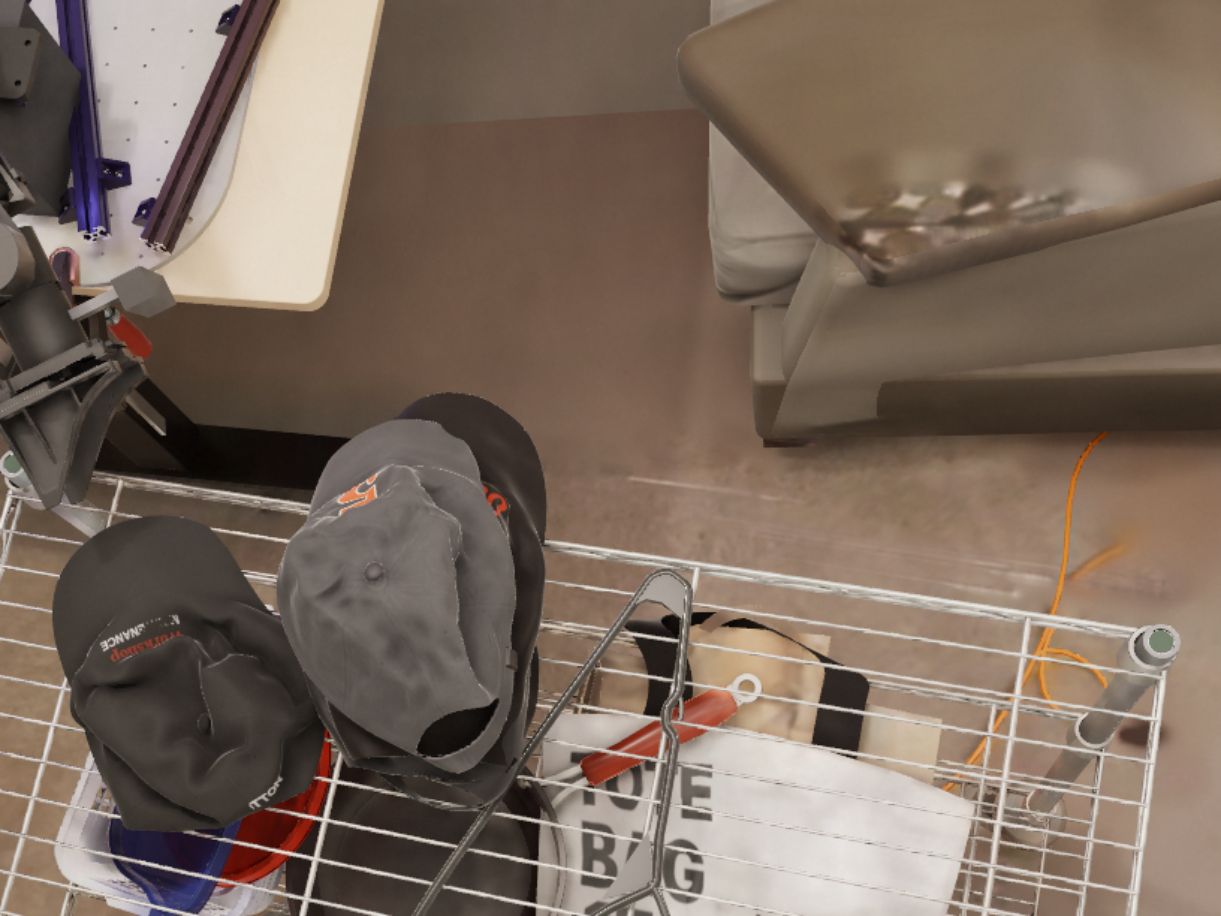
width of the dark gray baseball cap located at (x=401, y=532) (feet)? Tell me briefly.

0.5 ft or so.

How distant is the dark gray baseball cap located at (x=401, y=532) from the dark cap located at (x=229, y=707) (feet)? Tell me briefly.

Somewhere around 0.7 ft.

